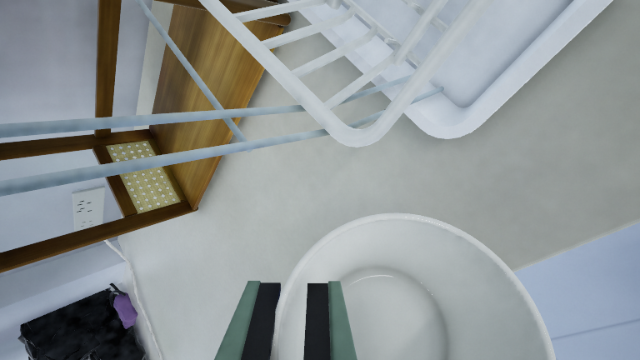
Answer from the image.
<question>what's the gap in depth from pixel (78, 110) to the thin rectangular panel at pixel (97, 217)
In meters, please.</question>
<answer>0.306 metres</answer>
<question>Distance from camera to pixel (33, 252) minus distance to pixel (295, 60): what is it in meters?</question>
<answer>0.076 metres</answer>
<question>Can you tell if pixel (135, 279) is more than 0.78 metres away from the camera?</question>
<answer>Yes</answer>
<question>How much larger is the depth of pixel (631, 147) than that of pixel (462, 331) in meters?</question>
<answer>0.022 metres</answer>
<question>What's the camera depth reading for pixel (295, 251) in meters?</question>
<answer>0.388 metres</answer>
